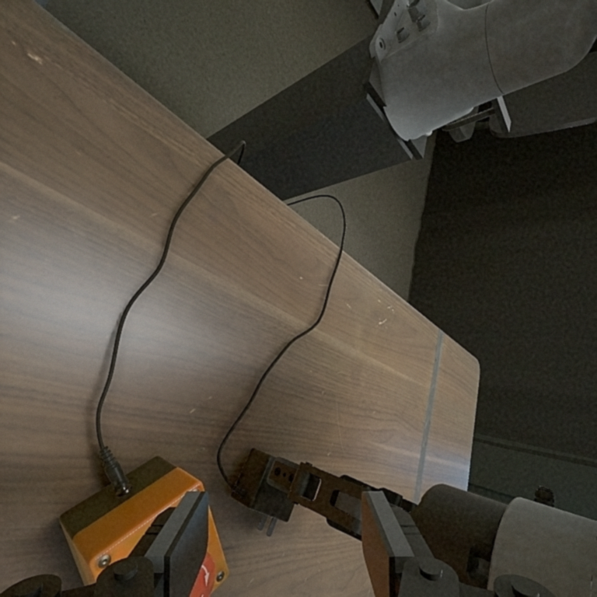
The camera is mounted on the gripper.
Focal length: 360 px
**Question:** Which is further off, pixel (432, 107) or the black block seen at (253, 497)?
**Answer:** Pixel (432, 107)

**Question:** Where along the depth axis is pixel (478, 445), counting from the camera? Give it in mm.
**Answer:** 1754 mm

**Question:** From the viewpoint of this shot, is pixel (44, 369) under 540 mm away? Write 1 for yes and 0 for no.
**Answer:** 1

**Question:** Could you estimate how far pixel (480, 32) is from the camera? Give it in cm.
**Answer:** 44.1 cm

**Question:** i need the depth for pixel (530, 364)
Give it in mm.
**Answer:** 1745 mm

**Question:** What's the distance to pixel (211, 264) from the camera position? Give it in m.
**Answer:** 0.325 m

